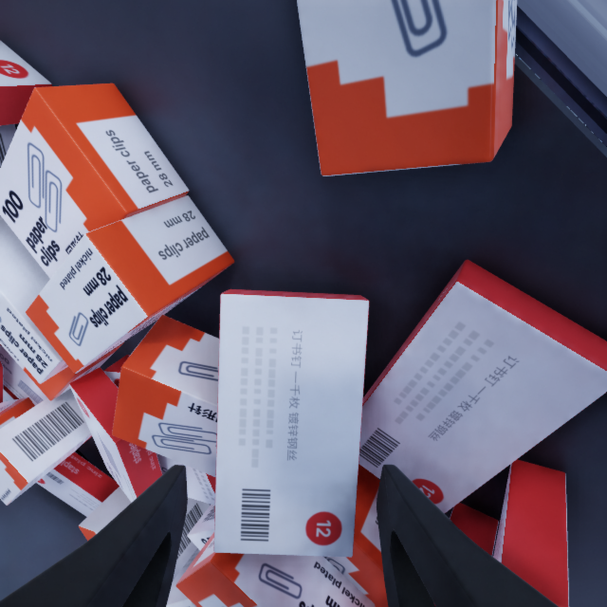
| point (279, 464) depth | 107 mm |
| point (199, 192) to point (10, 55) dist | 75 mm |
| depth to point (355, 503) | 108 mm |
